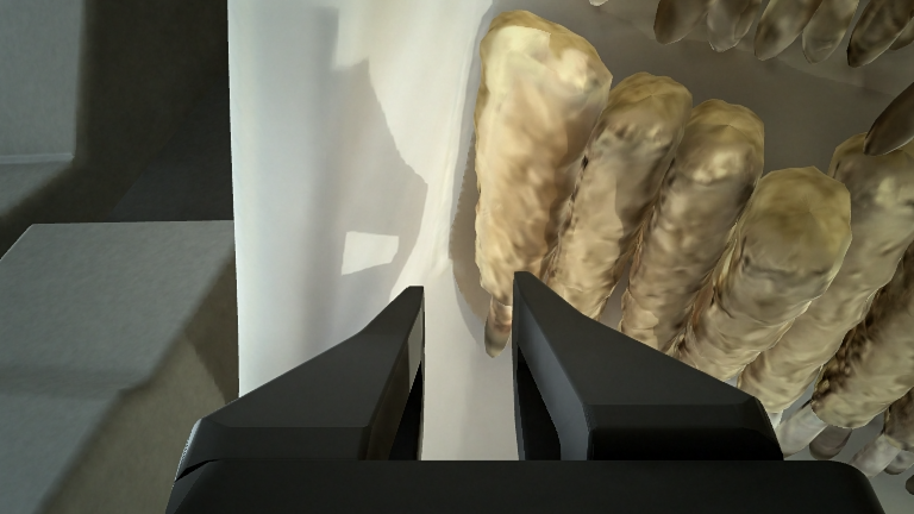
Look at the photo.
Q1. please estimate depth for the spot at column 47, row 318
Tell me briefly.
A1. Close to 19.6 in.

Q2. how far is the spot at column 670, row 121 in front of gripper along the direction its pointing
Tell me briefly.
A2. Approximately 0.4 in.

Q3. Is the closest approach of the TCP's axis to the spot at column 670, row 121 within 0.76 in? Reply YES or NO.
A3. NO

Q4. Is the target, the spot at column 47, row 318, left or right of where the fingers are? Tell me briefly.
A4. left

Q5. What left/right and up/down correction puts the spot at column 705, row 149 dead ahead of the jaws? Answer in a sentence.
A5. Correction is 1.6 in right and 1.1 in up.

Q6. Gripper vs the spot at column 47, row 318 in the camera picture: move up or move down to point straight at it? Answer in a sentence.
A6. The answer is down.

Q7. how far do the fingers have to go forward to get to the spot at column 705, row 149
Tell me briefly.
A7. The spot at column 705, row 149: 0.3 in.

